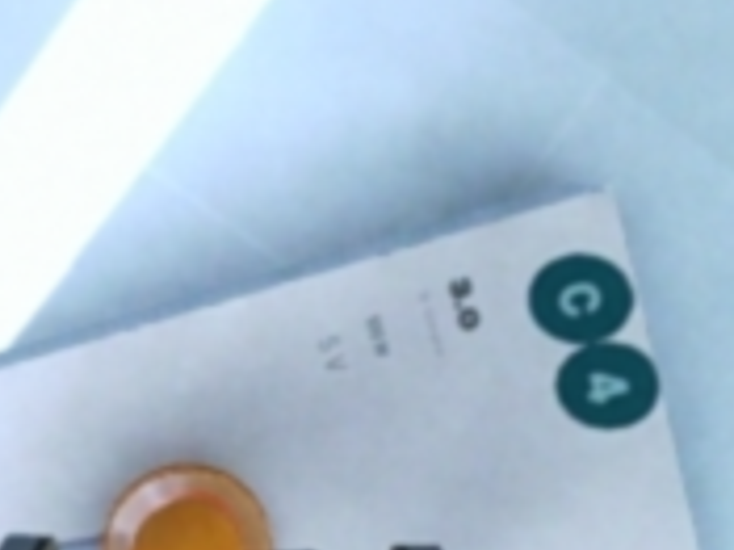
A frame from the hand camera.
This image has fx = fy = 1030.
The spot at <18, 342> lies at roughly 7.6 in from the camera.
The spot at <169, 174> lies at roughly 7.6 in from the camera.
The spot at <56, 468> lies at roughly 6.8 in from the camera.
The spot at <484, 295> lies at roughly 7.1 in from the camera.
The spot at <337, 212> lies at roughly 7.8 in from the camera.
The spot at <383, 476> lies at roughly 7.1 in from the camera.
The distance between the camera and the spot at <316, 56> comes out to 7.6 in.
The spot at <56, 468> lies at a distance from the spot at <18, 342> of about 1.2 in.
